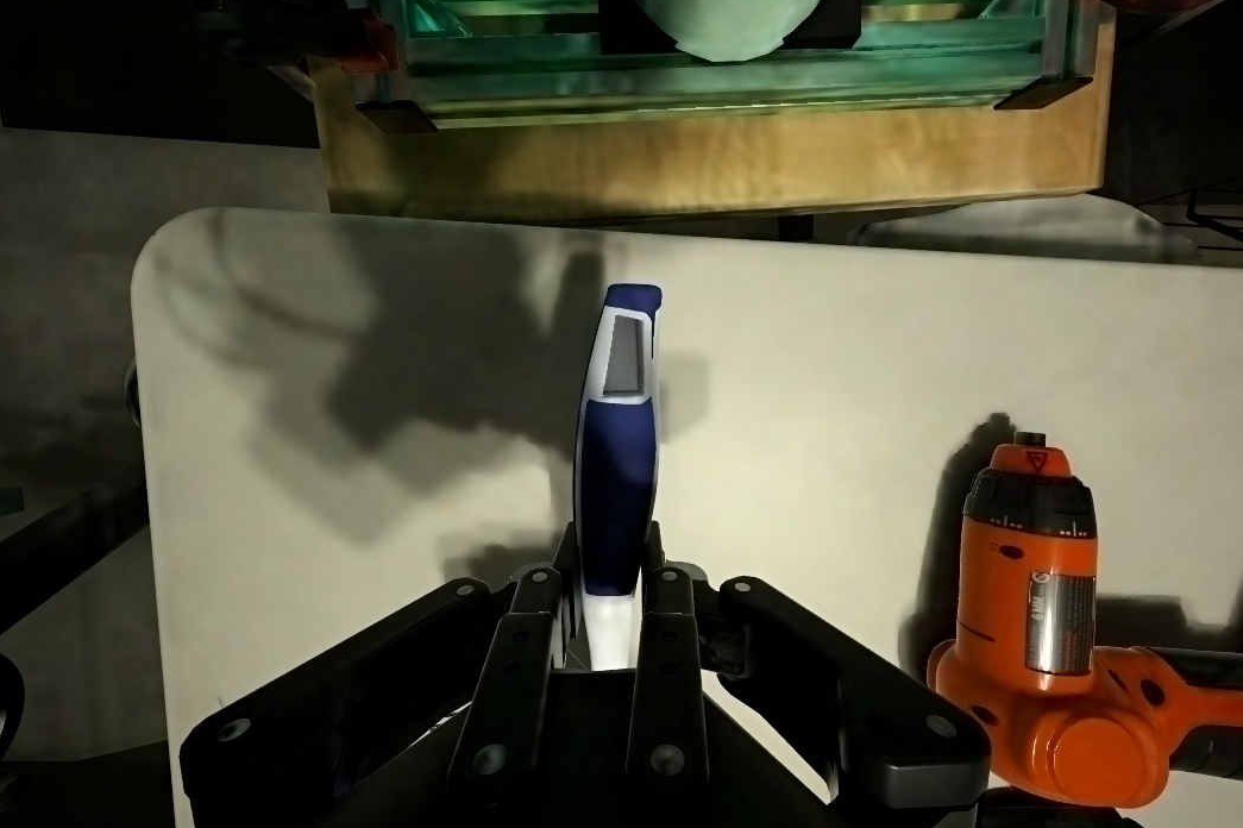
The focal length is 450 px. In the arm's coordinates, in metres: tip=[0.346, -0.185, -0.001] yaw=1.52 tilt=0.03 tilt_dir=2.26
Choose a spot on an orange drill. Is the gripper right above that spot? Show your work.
Orange drill: pixel (1080, 695)
Where the gripper would land: (617, 485)
Error right in the picture ~ 0.204 m
Error up in the picture ~ -0.078 m
Picture right, in the arm's axes = (cos(yaw), sin(yaw)) = (cos(1.52), sin(1.52)) = (0.051, 0.999)
Picture up, in the arm's axes = (-sin(yaw), cos(yaw)) = (-0.999, 0.051)
Move = error right * picture right + error up * picture up = 0.204 * (0.051, 0.999) + (-0.078) * (-0.999, 0.051) = (0.088, 0.200) m
Target = tip + move = (0.346, -0.185) + (0.088, 0.200) = (0.434, 0.015) m
Length of the move = sqrt(0.088**2 + 0.200**2) = 0.219 m
Lined up (within 0.02 m)? 0.219 >= 0.02, so no
